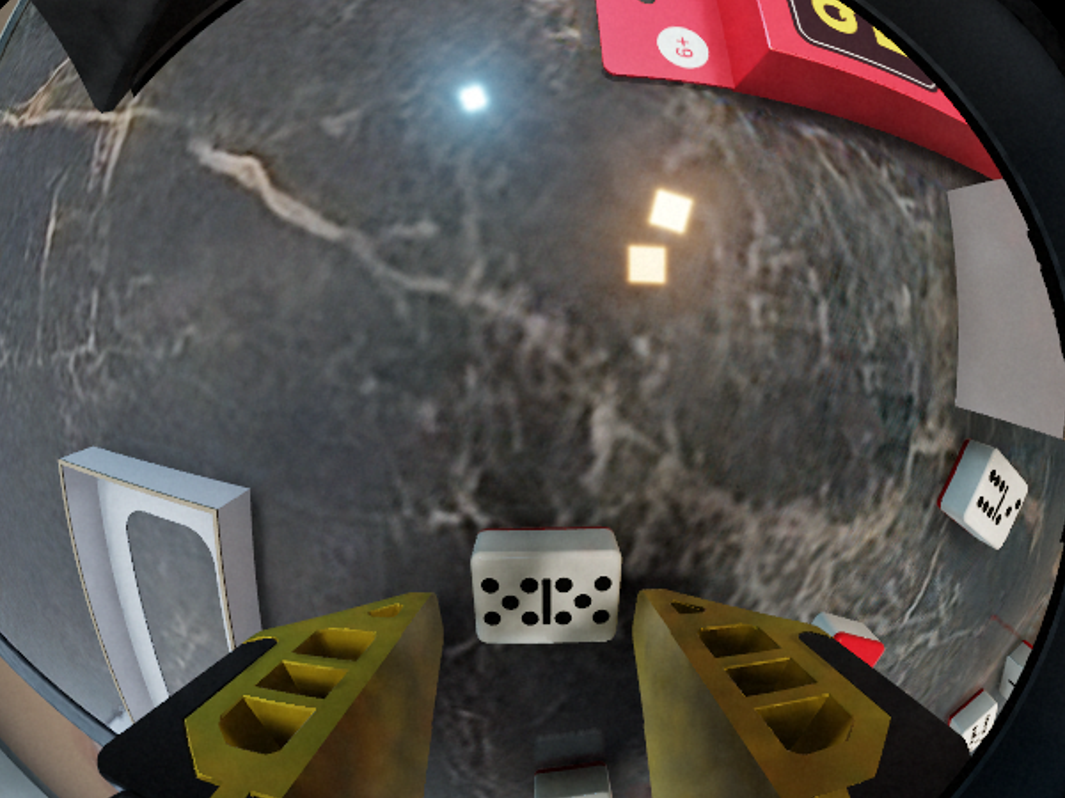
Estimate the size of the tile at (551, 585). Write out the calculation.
Physical size ~ 2.8 cm
Edge pixels: (472, 585), (619, 585)
Size in pixels = 619 - 472 = 147 px
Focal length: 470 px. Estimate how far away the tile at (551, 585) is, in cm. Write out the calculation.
Distance from the camera = focal length * physical size / size in pixels = 470 * 2.8 / 147 = 9.0 cm
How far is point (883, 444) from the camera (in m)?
0.09
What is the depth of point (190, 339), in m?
0.09
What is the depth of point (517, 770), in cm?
12.1
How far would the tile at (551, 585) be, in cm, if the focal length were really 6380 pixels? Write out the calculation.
Distance from the camera = focal length * physical size / size in pixels = 6380 * 2.8 / 147 = 121.5 cm
